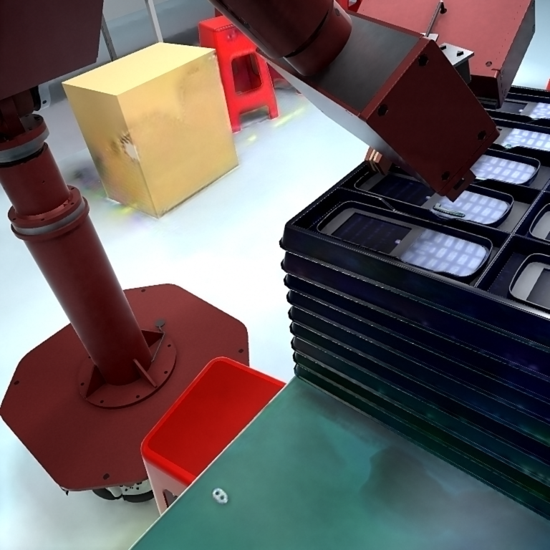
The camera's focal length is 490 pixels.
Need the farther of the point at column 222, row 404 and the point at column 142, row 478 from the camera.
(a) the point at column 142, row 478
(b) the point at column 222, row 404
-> (a)
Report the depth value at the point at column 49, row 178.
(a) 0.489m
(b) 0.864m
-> (b)
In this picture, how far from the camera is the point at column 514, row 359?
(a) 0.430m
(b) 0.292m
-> (b)
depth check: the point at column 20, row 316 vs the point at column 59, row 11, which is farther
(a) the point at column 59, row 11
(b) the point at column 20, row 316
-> (b)
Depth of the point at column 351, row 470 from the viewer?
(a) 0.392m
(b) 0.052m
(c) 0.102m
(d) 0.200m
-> (a)
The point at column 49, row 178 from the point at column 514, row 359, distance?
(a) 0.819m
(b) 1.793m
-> (a)
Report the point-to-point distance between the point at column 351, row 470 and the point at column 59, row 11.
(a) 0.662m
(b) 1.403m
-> (a)
